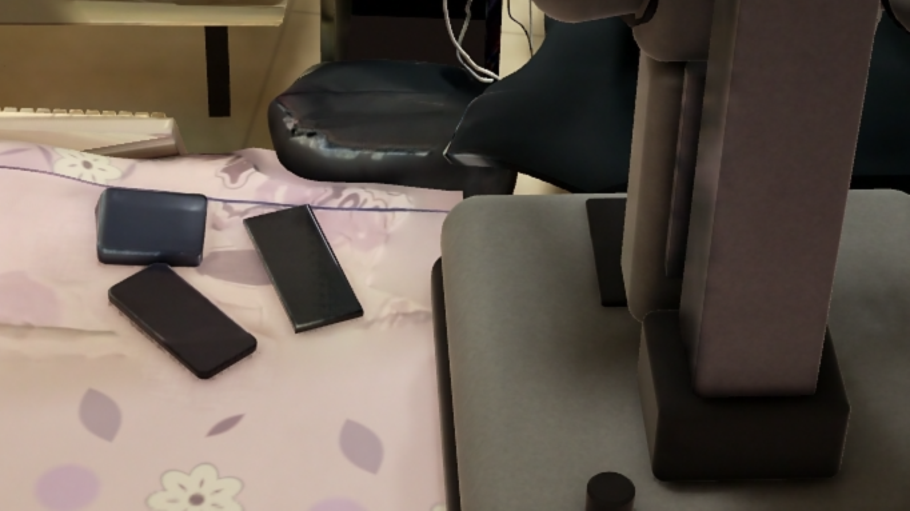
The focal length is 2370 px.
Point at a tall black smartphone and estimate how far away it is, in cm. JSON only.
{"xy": [272, 235], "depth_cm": 249.7}
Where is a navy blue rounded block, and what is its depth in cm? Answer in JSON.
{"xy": [119, 242], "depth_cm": 247.2}
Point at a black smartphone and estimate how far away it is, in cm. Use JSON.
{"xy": [206, 352], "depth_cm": 237.2}
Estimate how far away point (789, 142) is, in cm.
178.6
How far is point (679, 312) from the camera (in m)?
2.02
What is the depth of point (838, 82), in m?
1.75
